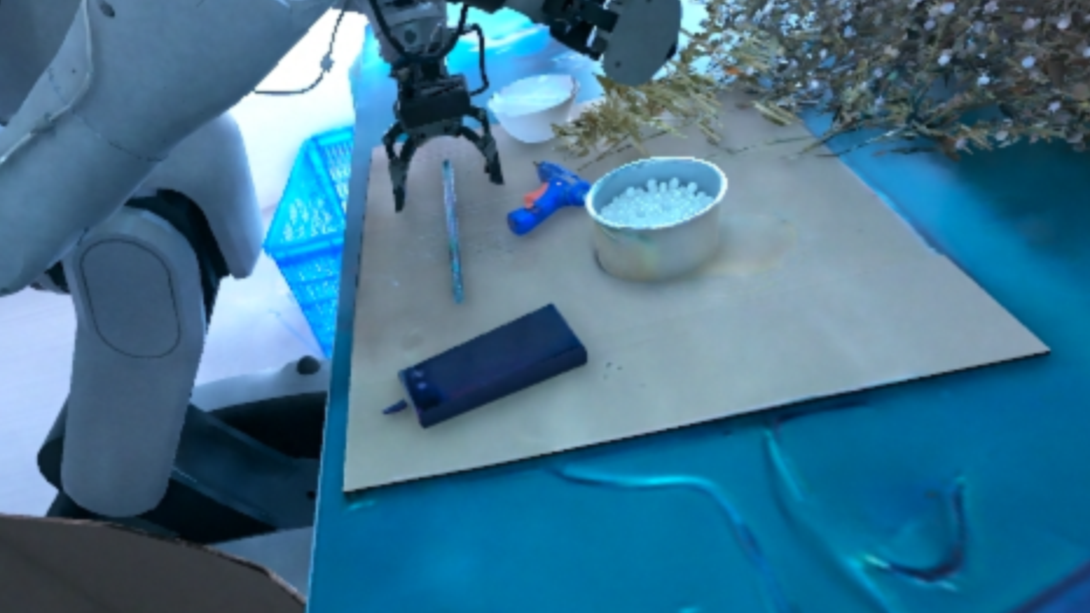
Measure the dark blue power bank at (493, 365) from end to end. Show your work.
True span: about 14.7 cm
Edges: (409, 401), (572, 332)
Span in the image = sqrt((572 - 409)^2 + (401 - 332)^2) = 177 px
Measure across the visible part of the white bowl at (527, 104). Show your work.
True span: about 11.3 cm
Edges: (488, 108), (572, 108)
Span in the image = 572 - 488 = 84 px
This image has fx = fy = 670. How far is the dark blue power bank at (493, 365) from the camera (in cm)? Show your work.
Depth = focal length * true span / span in the image = 670 * 14.7 / 177 = 55.6 cm
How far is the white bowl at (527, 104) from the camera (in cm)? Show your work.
Depth = focal length * true span / span in the image = 670 * 11.3 / 84 = 90.1 cm
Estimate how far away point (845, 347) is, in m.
0.51
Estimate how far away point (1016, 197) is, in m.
0.60
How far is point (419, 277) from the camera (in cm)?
70.8
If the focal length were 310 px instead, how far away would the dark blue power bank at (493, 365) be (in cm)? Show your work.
Depth = focal length * true span / span in the image = 310 * 14.7 / 177 = 25.7 cm
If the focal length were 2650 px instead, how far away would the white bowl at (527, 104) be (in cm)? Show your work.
Depth = focal length * true span / span in the image = 2650 * 11.3 / 84 = 356.5 cm
